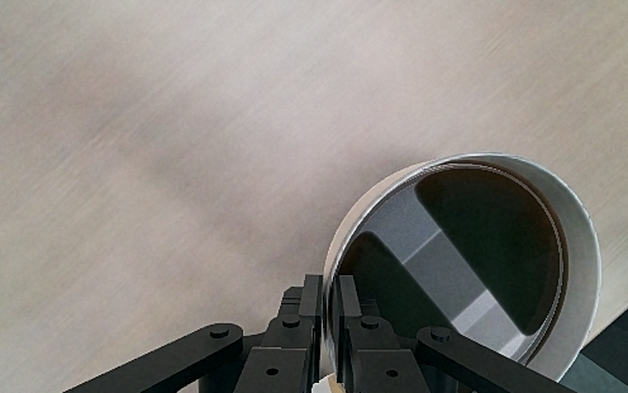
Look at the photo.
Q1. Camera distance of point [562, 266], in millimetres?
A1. about 173 millimetres

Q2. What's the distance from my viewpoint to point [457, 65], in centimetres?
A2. about 21.8 centimetres

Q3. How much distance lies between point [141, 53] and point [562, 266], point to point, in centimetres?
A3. about 21.0 centimetres

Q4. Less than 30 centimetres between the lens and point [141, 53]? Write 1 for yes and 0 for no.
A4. 1

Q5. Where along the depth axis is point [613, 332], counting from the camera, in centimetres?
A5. about 37.1 centimetres

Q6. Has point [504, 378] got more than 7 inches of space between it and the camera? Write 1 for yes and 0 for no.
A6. 0

